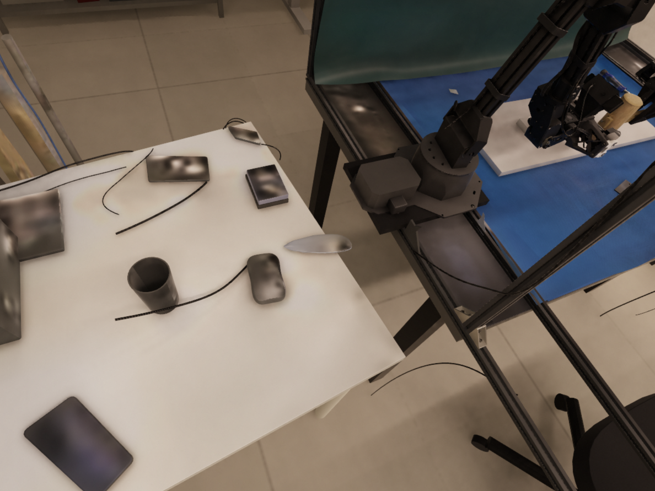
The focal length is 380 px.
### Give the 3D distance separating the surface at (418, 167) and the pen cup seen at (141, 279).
564 millimeters

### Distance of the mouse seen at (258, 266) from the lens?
684 millimeters

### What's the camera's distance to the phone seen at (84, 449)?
523 millimeters

